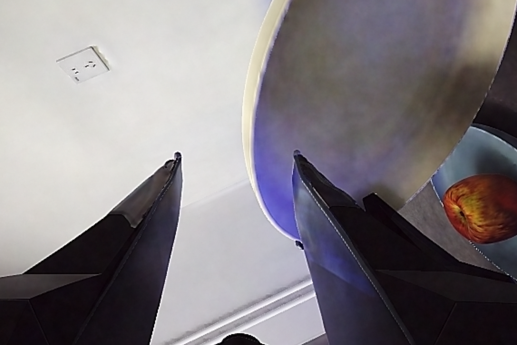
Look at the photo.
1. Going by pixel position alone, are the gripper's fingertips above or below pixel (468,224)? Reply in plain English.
The gripper's fingertips appear above pixel (468,224) in the image.
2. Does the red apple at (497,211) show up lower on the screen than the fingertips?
Yes.
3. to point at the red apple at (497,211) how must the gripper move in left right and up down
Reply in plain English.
26.0 centimeters right and 17.2 centimeters down in the gripper's frame.
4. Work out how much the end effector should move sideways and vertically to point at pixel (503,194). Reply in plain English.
The offset is 27.0 centimeters right and 16.0 centimeters down.
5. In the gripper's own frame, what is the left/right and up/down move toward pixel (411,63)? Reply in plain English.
Roughly 10.9 centimeters right and 0.1 centimeters up.
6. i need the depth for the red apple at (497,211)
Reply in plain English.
34.1 centimeters or so.
